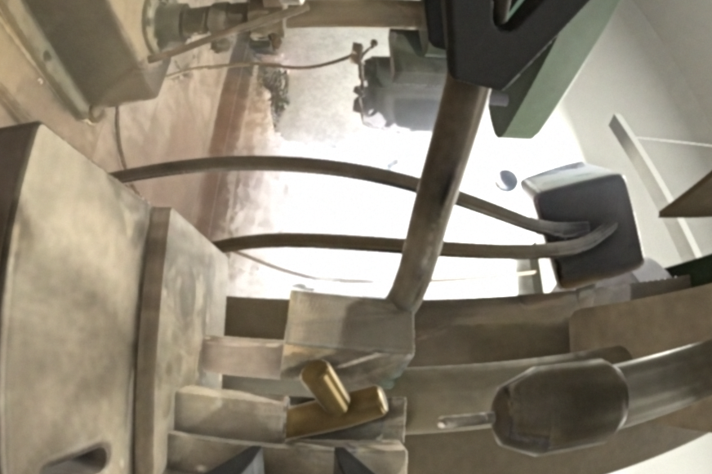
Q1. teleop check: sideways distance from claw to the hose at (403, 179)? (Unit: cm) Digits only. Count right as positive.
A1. +6

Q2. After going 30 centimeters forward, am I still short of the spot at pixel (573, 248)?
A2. No.

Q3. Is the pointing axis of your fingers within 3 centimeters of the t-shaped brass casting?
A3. Yes.

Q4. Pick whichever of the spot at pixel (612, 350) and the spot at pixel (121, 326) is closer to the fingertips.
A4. spot at pixel (121, 326)

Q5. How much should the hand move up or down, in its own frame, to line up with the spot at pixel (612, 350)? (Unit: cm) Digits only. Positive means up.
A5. -4

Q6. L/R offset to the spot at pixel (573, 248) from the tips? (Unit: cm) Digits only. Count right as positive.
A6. +19

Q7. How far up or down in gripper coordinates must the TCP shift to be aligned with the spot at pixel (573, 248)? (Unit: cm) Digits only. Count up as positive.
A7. +4

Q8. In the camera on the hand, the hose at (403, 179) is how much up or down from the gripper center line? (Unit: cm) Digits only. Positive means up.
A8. +9

